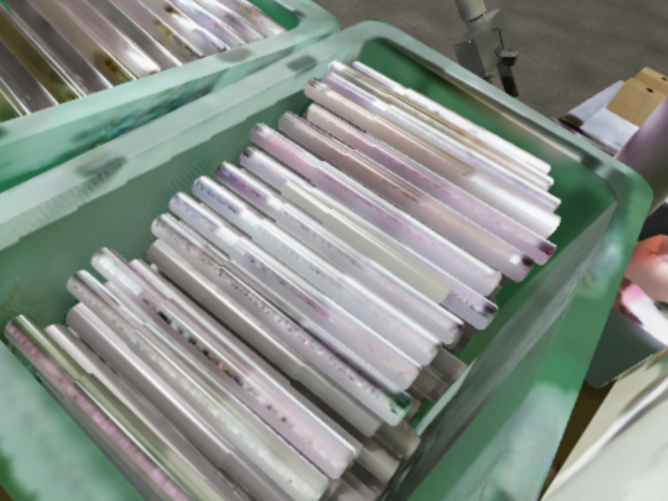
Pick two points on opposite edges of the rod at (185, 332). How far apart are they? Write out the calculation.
Physical size ≈ 12.6 cm
Endpoints: (93, 255), (346, 466)
Size in pixels = √((346 − 93)² + (466 − 255)²) = 329 px
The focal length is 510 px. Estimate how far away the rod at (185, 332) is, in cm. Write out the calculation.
Depth = focal length × physical size ÷ size in pixels = 510 × 12.6 ÷ 329 = 19.5 cm
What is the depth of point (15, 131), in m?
0.210
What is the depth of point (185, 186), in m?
0.254
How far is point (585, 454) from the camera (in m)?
0.298
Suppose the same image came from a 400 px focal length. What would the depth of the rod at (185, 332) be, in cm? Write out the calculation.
Depth = focal length × physical size ÷ size in pixels = 400 × 12.6 ÷ 329 = 15.3 cm
